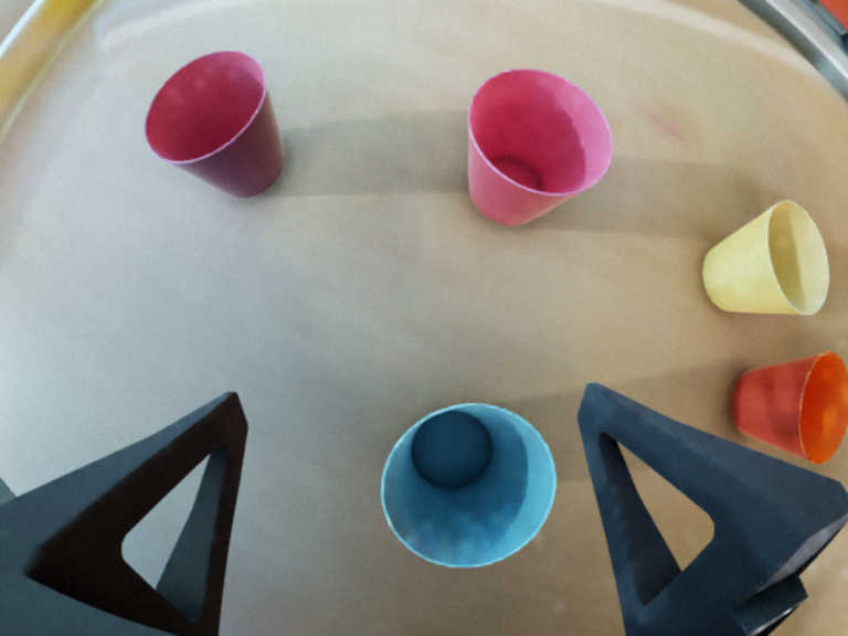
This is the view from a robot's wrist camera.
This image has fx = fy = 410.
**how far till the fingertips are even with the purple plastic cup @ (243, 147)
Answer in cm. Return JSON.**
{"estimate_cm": 12.8}

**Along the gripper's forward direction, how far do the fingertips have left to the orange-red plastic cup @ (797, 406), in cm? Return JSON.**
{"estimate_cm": 2.9}

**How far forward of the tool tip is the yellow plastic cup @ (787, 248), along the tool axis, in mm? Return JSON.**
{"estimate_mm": 115}

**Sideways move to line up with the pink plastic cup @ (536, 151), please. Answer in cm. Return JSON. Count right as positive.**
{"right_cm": 8.6}

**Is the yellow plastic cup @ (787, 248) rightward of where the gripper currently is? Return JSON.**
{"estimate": true}

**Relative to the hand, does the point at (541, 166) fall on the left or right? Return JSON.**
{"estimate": "right"}

